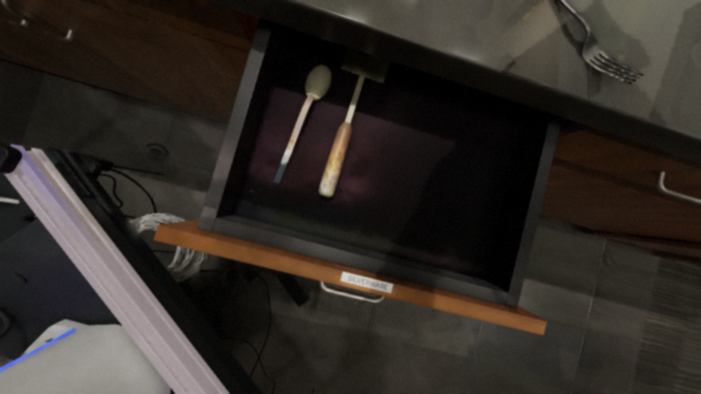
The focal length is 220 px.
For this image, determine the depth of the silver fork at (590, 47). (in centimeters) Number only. 25.7
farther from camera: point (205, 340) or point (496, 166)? point (496, 166)
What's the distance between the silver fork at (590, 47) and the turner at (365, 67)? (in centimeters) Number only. 27.5
